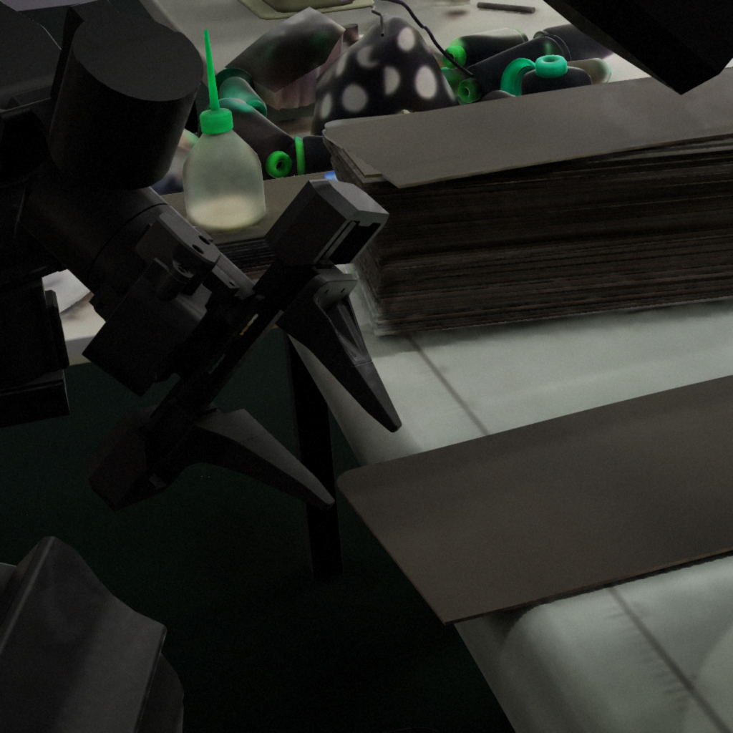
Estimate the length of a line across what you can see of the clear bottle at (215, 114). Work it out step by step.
True size ≈ 16.0 cm
Edge pixels: (206, 29), (228, 232)
Apparent size = sqrt((228 - 206)^2 + (232 - 29)^2) = 204 px
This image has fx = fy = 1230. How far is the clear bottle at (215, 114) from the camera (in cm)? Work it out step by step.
Depth = focal length * true size / apparent size = 1230 * 16.0 / 204 = 96.5 cm
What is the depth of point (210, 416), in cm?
59.7
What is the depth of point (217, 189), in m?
0.992
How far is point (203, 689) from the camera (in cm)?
161.5
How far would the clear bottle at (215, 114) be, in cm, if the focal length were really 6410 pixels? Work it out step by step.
Depth = focal length * true size / apparent size = 6410 * 16.0 / 204 = 502.7 cm
